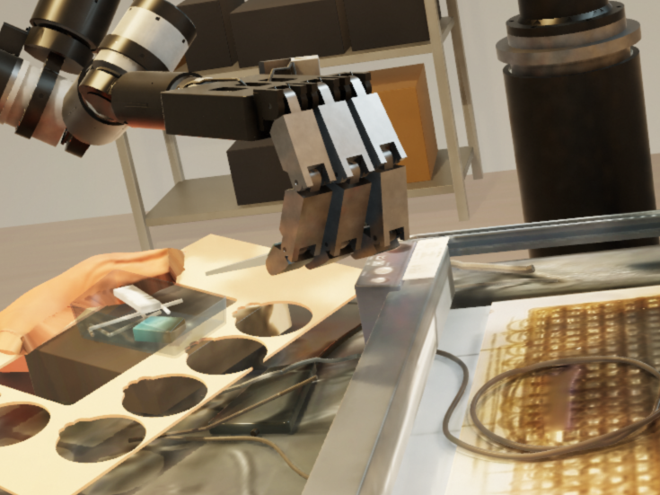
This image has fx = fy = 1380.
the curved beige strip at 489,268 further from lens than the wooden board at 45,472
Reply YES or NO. YES.
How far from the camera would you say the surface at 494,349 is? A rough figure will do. 119 centimeters.
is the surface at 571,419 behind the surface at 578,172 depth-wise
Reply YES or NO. NO.
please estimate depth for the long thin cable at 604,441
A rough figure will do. 100 centimeters.
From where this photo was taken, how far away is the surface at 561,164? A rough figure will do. 156 centimeters.
